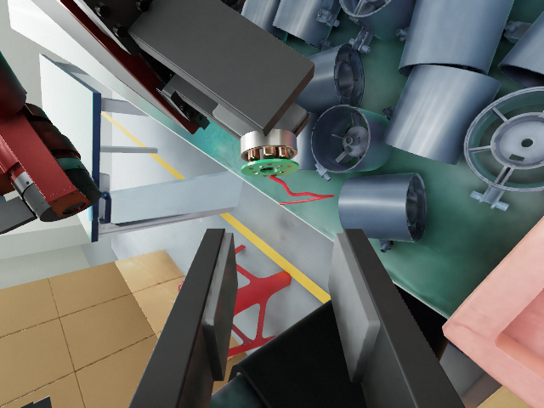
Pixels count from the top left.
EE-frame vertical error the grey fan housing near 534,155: 2cm up
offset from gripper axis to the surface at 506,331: 16cm right / 10cm down
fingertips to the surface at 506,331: 19cm
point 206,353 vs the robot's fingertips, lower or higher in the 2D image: lower
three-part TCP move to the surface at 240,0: 2cm left / 9cm up / 8cm forward
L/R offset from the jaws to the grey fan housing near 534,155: 14cm right
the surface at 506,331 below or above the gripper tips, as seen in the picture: below
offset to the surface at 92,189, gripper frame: 25cm left / 9cm down / 24cm forward
